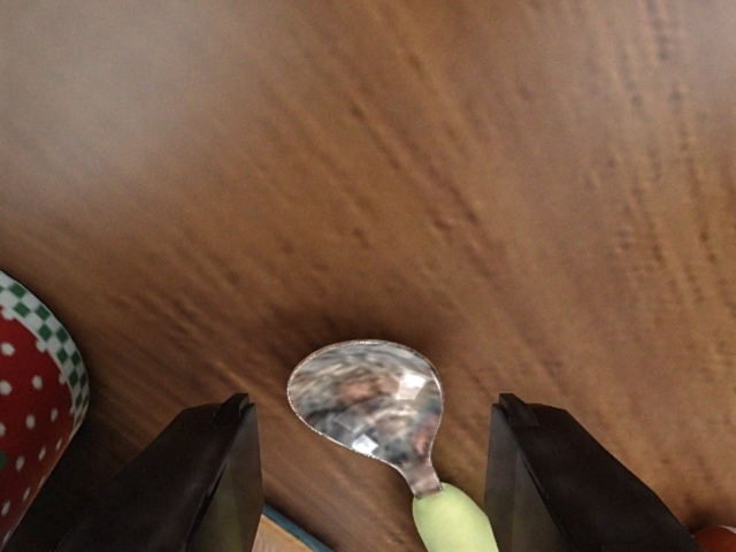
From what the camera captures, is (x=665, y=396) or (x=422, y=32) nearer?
(x=422, y=32)

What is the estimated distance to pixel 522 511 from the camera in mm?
78

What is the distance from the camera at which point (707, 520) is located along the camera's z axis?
0.483 feet

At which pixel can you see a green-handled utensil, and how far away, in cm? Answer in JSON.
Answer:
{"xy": [357, 409], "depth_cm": 11.8}

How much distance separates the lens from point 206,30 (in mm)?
84

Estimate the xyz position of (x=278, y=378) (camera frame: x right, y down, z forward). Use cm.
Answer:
(-2.1, 2.4, 12.0)

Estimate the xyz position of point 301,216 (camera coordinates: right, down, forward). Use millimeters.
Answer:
(-13, -11, 100)

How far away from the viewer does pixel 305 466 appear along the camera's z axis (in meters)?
0.135

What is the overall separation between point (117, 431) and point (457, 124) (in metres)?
0.108

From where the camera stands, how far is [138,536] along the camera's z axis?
0.062m

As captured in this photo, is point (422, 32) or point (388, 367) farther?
point (388, 367)

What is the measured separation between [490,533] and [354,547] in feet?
0.143

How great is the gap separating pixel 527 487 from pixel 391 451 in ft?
0.169

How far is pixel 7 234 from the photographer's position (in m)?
0.102

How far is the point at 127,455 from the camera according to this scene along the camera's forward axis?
0.133m

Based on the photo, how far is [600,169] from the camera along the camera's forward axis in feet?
0.313

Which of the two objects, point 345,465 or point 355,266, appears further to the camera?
point 345,465

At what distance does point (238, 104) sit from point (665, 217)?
8.2cm
